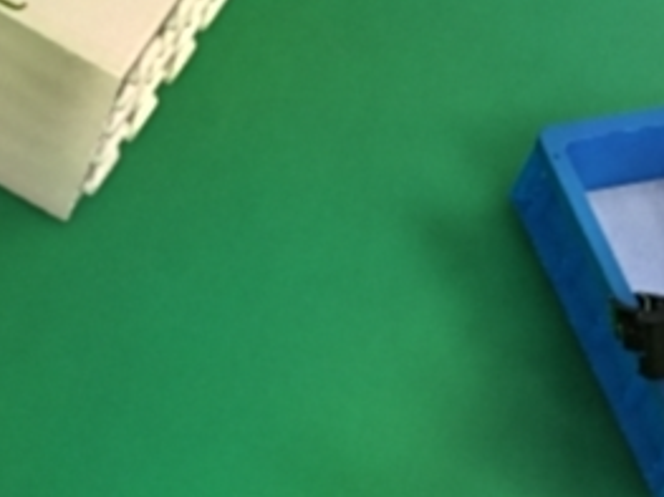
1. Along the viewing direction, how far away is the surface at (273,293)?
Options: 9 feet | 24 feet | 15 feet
15 feet
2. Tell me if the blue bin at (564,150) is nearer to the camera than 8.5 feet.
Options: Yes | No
No
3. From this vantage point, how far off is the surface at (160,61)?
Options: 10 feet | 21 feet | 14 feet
14 feet
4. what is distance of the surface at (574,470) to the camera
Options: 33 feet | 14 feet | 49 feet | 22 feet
14 feet
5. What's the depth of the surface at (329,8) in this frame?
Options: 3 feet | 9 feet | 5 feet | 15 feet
15 feet
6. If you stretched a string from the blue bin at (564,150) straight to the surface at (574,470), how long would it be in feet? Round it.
1 foot.
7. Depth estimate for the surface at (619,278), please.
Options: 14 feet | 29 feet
14 feet
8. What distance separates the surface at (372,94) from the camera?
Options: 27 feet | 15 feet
15 feet
